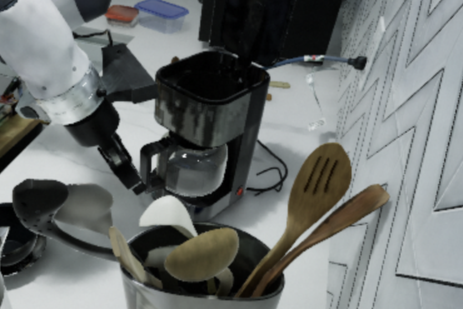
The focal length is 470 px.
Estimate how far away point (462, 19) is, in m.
0.446
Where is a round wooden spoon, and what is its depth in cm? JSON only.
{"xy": [217, 258], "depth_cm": 40.5}
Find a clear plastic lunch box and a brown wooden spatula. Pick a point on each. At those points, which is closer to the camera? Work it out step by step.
Clear plastic lunch box: pixel (155, 24), depth ~ 149.6 cm
Brown wooden spatula: pixel (354, 210), depth ~ 54.5 cm
Comparison: 54.5 < 149.6
Answer: brown wooden spatula
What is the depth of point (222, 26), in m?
0.808
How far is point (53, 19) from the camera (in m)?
0.529
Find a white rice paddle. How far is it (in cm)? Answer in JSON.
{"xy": [158, 210], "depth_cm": 57.7}
